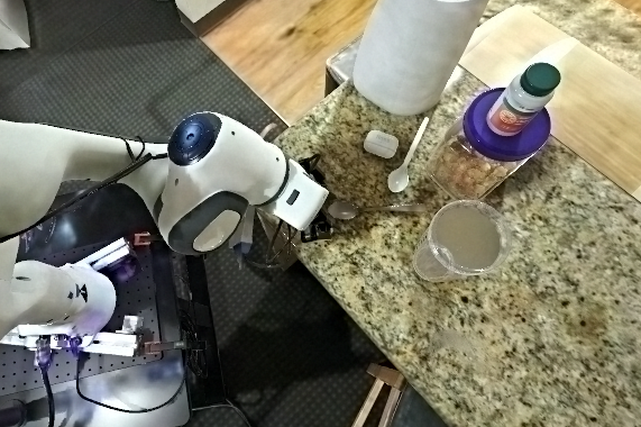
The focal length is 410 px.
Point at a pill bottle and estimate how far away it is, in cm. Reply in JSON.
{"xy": [509, 117], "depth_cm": 54.4}
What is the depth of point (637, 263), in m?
0.672
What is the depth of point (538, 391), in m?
0.630
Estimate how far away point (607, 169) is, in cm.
81.4
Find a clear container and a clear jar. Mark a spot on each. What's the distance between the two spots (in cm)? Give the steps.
Clear container: at (445, 243), depth ≈ 69.7 cm
Clear jar: at (466, 174), depth ≈ 64.9 cm
Gap across the image ≈ 11.3 cm
Depth gap = 69.7 − 64.9 = 4.8 cm
Distance = √(gap across the image² + depth gap²) = √(11.3² + 4.8²) = 12.3 cm
